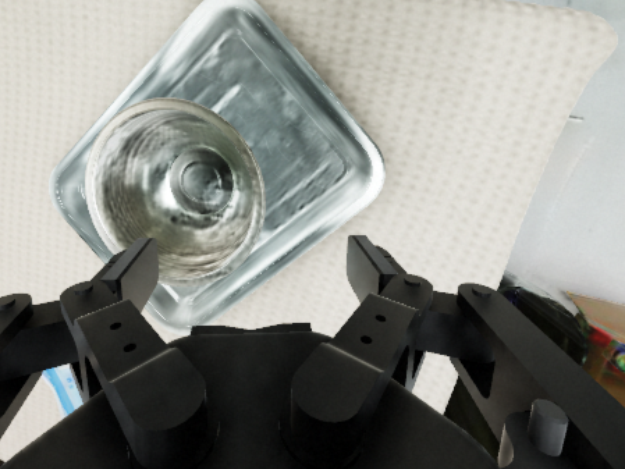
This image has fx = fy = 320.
Depth estimate for point column 504, row 28, please.
1. 20.5 cm
2. 34.6 cm
1. 20.5 cm
Depth estimate for point column 212, row 95, please.
1. 22.9 cm
2. 14.4 cm
1. 22.9 cm
Depth estimate for point column 128, row 262, please.
1. 11.0 cm
2. 17.4 cm
1. 11.0 cm
Depth estimate for point column 198, row 208, please.
1. 41.1 cm
2. 26.6 cm
3. 63.5 cm
4. 17.2 cm
2. 26.6 cm
Depth estimate for point column 4, row 21, please.
1. 42.7 cm
2. 15.0 cm
3. 30.1 cm
4. 21.2 cm
4. 21.2 cm
Depth estimate for point column 74, row 124, please.
1. 12.4 cm
2. 6.2 cm
3. 24.7 cm
4. 3.1 cm
3. 24.7 cm
Distance of point column 24, row 198 from the lens?
1. 28.1 cm
2. 7.1 cm
3. 3.6 cm
4. 14.1 cm
1. 28.1 cm
For the log: distance between point column 4, row 21 and point column 198, row 208?
1. 15.7 cm
2. 24.2 cm
3. 10.2 cm
4. 6.6 cm
2. 24.2 cm
